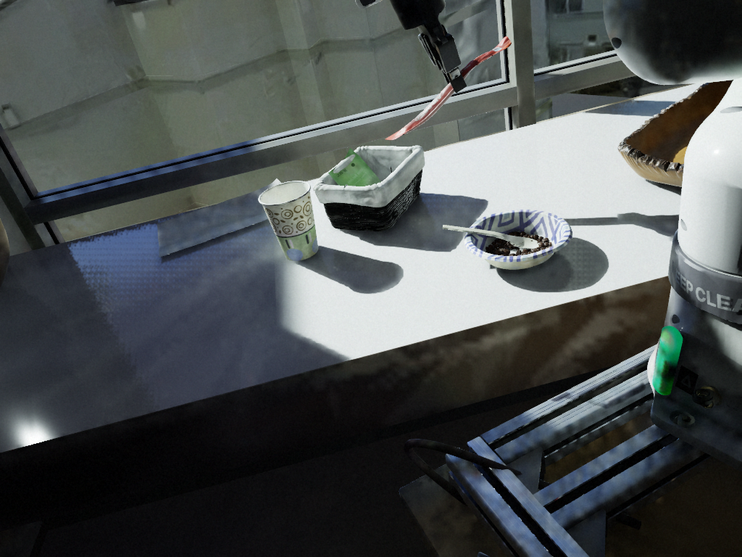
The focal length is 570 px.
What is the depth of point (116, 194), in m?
1.347
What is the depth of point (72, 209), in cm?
134.8
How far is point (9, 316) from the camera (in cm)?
101.2
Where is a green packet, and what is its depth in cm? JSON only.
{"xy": [357, 167], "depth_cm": 109.1}
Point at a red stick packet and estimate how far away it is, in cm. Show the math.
Location: (417, 121)
Opposite edges: (395, 139), (452, 89)
Apparent span = √((452 − 395)² + (139 − 89)²) = 76 px
Physical span ≈ 12.5 cm
Depth = focal length × physical span ÷ apparent span = 570 × 12.5 ÷ 76 = 93.8 cm
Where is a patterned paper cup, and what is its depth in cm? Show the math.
Location: (294, 235)
Opposite edges: (283, 182), (293, 260)
Apparent span = √((293 − 283)² + (260 − 182)²) = 79 px
Physical span ≈ 13.4 cm
Depth = focal length × physical span ÷ apparent span = 570 × 13.4 ÷ 79 = 96.7 cm
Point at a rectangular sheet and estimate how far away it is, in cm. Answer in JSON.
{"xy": [233, 208], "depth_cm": 121.9}
